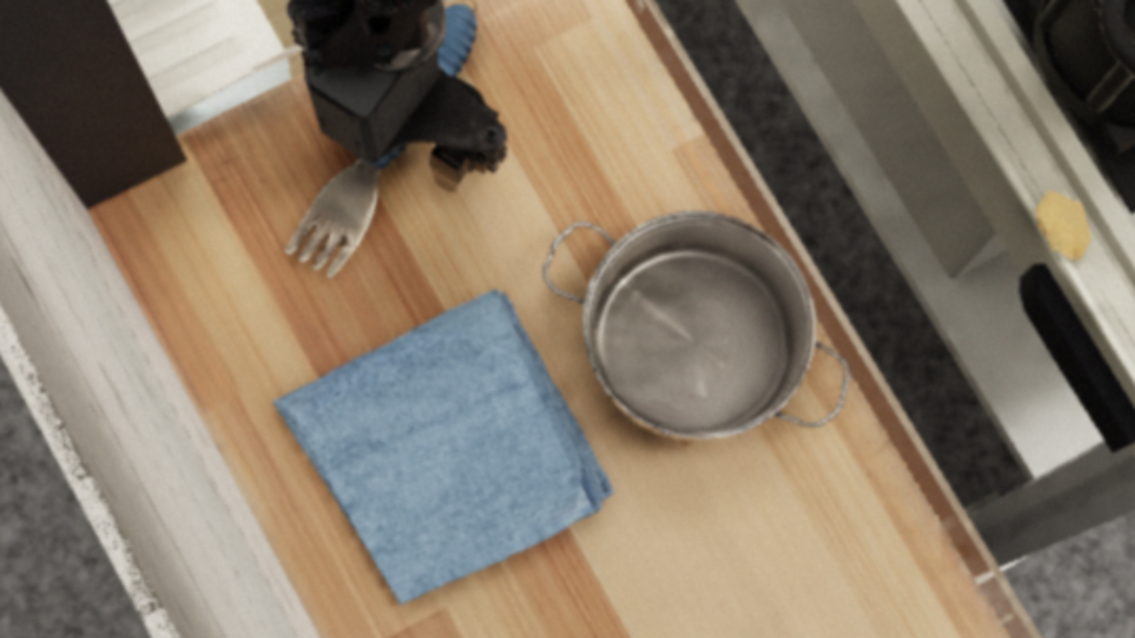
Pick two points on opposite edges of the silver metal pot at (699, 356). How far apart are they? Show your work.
True size ~ 9.8 cm
Edge pixels: (684, 211), (708, 439)
Apparent size = sqrt((708 - 684)**2 + (439 - 211)**2) = 229 px
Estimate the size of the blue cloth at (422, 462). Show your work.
True size ~ 10.5 cm
Edge pixels: (340, 508), (557, 388)
Apparent size = sqrt((557 - 340)**2 + (508 - 388)**2) = 248 px
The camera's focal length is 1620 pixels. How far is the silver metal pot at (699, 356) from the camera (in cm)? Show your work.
Distance = focal length * true size / apparent size = 1620 * 9.8 / 229 = 69.3 cm
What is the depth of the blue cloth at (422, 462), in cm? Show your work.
Distance = focal length * true size / apparent size = 1620 * 10.5 / 248 = 68.6 cm
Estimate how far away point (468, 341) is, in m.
0.691
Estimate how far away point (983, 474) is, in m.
1.260
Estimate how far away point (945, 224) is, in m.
1.036
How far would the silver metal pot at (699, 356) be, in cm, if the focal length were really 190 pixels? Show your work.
Distance = focal length * true size / apparent size = 190 * 9.8 / 229 = 8.1 cm
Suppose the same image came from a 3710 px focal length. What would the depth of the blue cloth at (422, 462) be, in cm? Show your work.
Distance = focal length * true size / apparent size = 3710 * 10.5 / 248 = 157.1 cm
